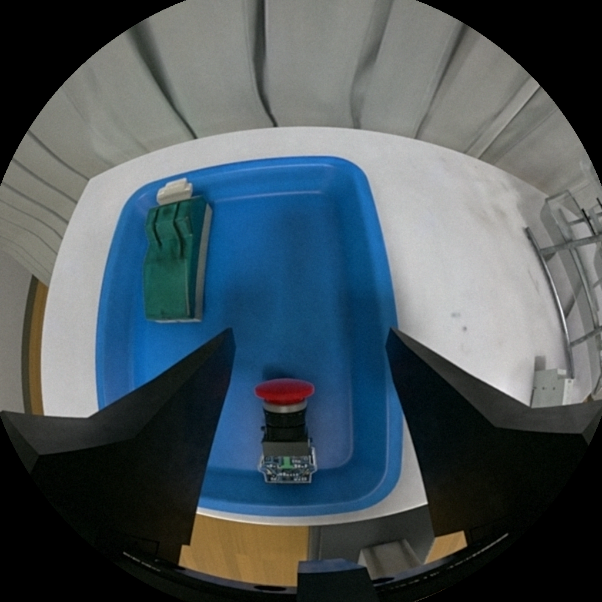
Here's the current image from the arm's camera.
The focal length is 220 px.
the silver mesh rack at (544, 263) depth estimate	6.9 inches
viewer distance to point (85, 311)	6.7 inches
depth reading for point (407, 388)	2.6 inches
camera-to-point (539, 380) distance	5.4 inches
